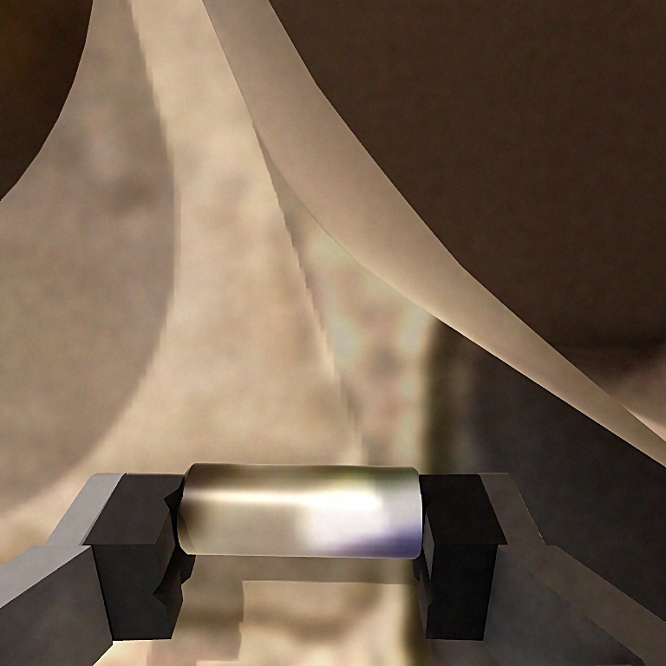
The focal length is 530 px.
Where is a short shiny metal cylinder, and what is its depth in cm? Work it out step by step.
Pixel: (354, 524)
Edges: (177, 509), (422, 512)
Apparent size = √((422 - 177)² + (512 - 509)²) = 245 px
Physical size ≈ 3.6 cm
Depth = focal length · physical size / apparent size = 530 · 3.6 / 245 = 7.8 cm
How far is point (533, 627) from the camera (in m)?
0.065
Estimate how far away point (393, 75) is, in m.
0.088
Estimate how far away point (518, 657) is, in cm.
6.9
